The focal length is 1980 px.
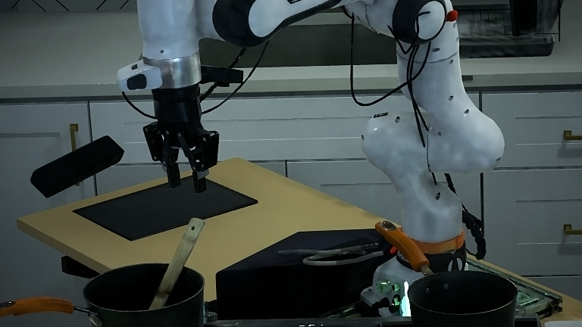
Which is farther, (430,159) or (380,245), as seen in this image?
(380,245)

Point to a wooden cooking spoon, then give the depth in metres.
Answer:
(162, 297), 3.141 metres

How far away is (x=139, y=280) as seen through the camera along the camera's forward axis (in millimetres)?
3189

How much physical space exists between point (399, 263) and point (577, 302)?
15.83 inches

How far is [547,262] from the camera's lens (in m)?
4.715

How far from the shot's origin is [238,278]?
3665 millimetres

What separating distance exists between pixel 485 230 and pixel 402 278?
1.090m

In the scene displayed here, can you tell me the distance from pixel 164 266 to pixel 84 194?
1.584 m

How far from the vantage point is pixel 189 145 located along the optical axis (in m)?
3.108

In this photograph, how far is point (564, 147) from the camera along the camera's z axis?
15.134 ft

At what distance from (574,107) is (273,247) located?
1.108 m

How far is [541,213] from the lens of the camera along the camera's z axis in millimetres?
4677

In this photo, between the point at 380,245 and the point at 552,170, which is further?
the point at 552,170

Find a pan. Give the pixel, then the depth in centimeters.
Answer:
[478, 307], 315.1 centimeters

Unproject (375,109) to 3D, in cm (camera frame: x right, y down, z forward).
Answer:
(19.6, -12.6, 461.1)

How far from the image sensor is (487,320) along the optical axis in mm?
2998

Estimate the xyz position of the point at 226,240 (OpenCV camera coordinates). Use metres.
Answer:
(-0.135, 0.162, 4.185)

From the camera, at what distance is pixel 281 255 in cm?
372.2

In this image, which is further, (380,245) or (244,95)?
(244,95)
